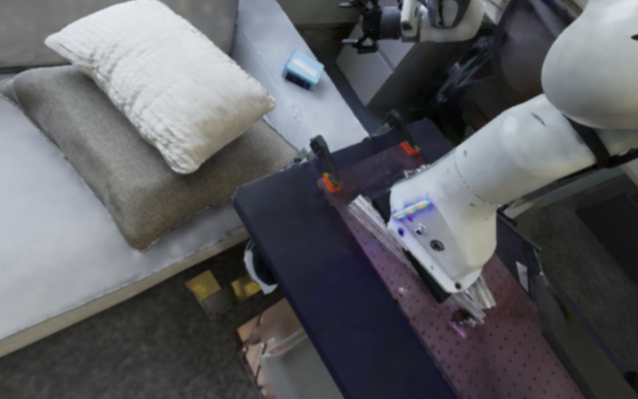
Input: what depth is pixel (413,146) at
Output: 691 mm
Input: Next: the light blue box at (302,64) or the filing cabinet drawer at (369,74), which is closer to the camera?
Output: the light blue box
Input: what depth is the black orange clamp at (404,132) at
Output: 688 mm
